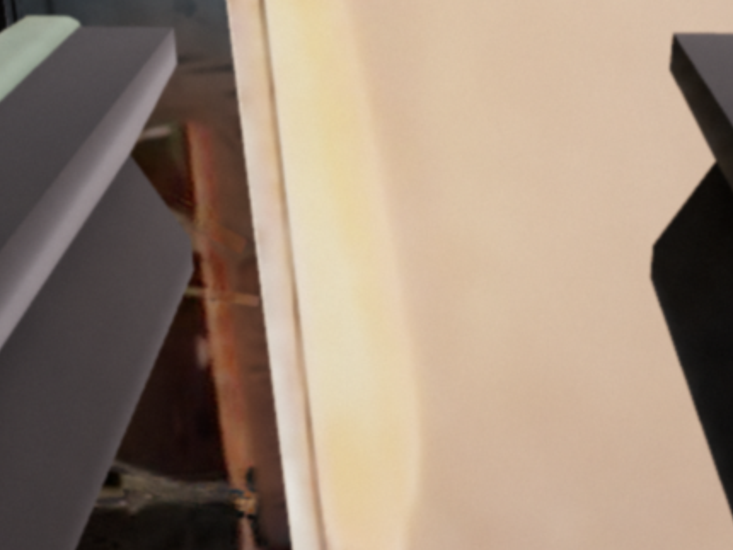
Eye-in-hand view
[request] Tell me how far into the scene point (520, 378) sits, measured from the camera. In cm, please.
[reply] 26.5
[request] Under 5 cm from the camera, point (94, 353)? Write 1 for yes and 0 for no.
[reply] 0
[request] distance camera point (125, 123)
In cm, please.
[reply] 8.4
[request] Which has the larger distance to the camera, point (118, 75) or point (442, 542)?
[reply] point (442, 542)
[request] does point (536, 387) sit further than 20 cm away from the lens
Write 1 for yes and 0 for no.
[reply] 1
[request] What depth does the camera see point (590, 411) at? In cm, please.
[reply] 26.5
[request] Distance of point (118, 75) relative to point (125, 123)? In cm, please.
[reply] 0.5
